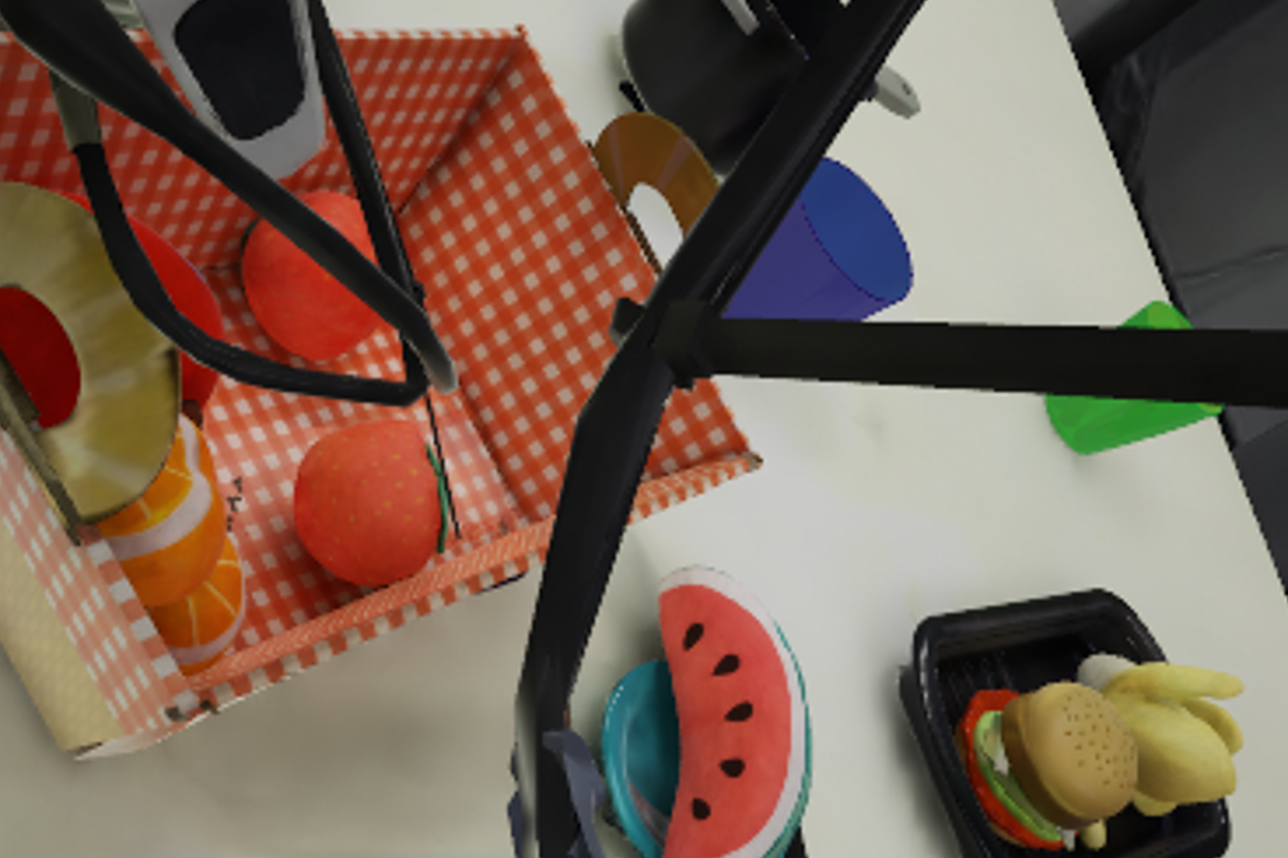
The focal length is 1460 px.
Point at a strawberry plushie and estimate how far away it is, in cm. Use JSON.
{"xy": [383, 492], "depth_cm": 45.7}
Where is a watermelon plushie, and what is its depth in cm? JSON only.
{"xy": [750, 730], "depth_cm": 52.8}
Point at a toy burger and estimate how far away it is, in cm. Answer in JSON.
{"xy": [1048, 782], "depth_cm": 64.9}
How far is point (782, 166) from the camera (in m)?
0.126
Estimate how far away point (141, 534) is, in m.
0.358
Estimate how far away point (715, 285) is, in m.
0.130
